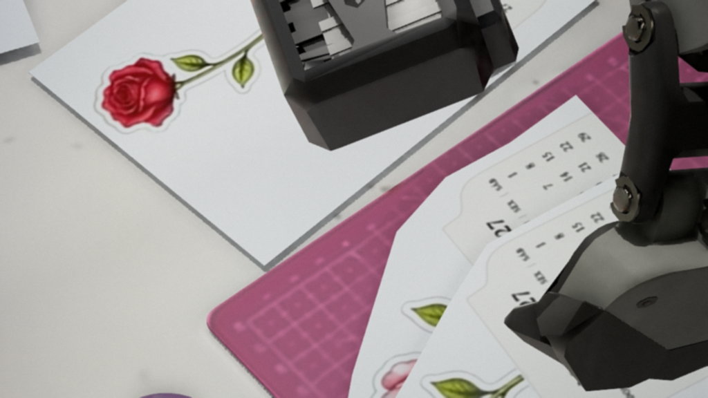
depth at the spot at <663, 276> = 0.51 metres
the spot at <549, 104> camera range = 0.85 metres
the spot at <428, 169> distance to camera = 0.84 metres
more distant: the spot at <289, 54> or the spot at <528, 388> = the spot at <528, 388>
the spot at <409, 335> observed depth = 0.79 metres
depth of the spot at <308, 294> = 0.81 metres
